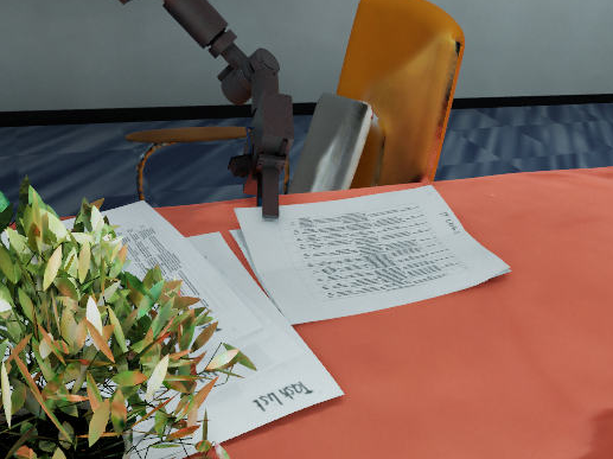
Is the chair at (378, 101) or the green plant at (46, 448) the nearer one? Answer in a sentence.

The green plant is closer to the camera.

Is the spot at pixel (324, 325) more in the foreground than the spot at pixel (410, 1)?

yes

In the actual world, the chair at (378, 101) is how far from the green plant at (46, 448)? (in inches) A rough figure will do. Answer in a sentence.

It's about 39 in.

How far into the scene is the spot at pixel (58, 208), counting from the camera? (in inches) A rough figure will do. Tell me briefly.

Around 90 in.

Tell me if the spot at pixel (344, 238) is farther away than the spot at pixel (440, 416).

yes

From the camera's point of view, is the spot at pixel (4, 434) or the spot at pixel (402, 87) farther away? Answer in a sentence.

The spot at pixel (402, 87) lies farther out.

